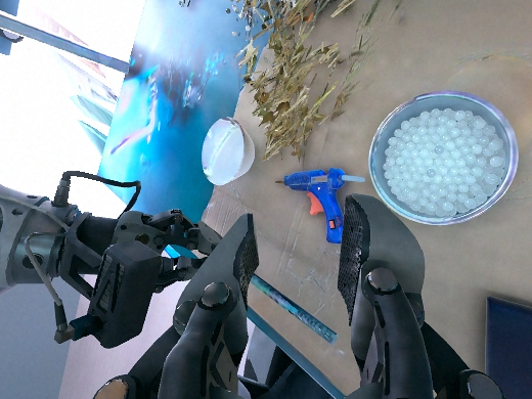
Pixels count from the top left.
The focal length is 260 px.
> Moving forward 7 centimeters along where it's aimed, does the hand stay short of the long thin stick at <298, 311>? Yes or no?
No
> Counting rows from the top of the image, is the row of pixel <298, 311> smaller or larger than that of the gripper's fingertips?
The row number is larger for pixel <298, 311>.
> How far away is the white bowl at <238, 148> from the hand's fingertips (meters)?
Straight-line range from the fingertips to the white bowl at <238, 148>: 0.397 meters.
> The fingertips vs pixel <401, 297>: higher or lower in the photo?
The fingertips are higher in the photo.
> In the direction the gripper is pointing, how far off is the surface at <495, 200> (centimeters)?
Counting only the direction the gripper points, the surface at <495, 200> is ahead of the jaw tips by 6.4 centimeters.
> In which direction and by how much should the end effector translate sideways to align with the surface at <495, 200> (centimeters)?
The left/right gap between the gripper fingers and the surface at <495, 200> measures 16.0 centimeters right.
